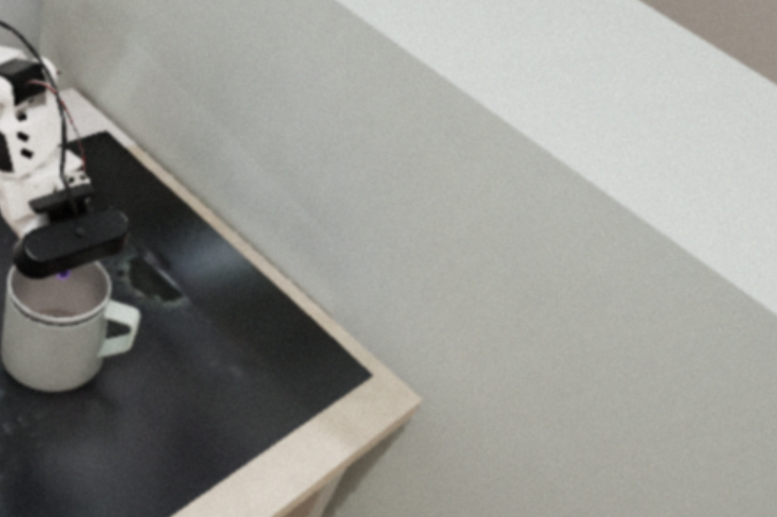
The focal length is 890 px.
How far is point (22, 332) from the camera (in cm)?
75.7
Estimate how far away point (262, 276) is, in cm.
99.1
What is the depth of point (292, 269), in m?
0.992
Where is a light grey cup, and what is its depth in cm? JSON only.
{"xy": [53, 313], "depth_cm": 85.0}
